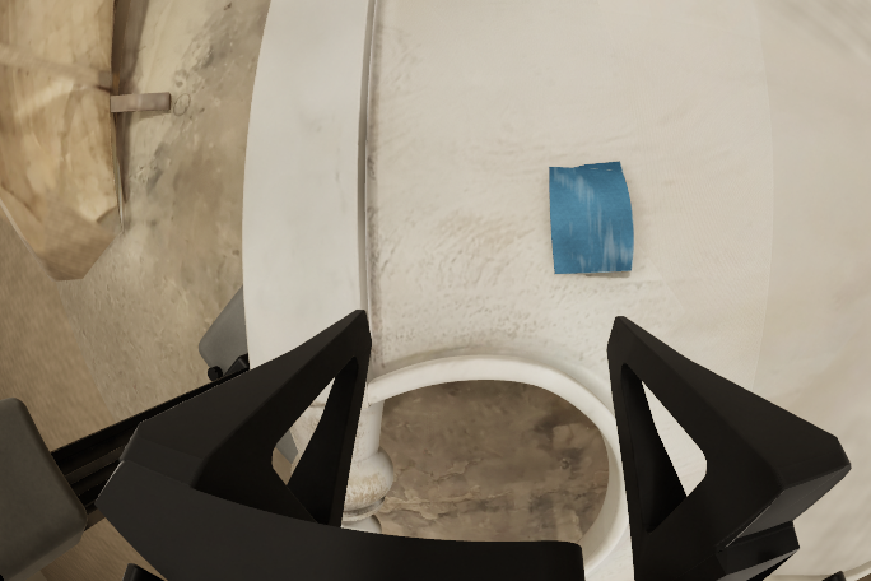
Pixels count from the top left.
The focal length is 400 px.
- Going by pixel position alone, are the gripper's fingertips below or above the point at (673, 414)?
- above
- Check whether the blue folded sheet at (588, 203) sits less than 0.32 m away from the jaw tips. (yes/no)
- yes
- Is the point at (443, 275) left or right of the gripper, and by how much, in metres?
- left 0.031 m
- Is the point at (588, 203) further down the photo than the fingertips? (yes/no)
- no
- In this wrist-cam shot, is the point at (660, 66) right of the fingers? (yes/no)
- yes
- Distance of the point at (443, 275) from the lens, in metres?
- 0.258 m
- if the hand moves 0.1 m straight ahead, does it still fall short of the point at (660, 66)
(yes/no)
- yes
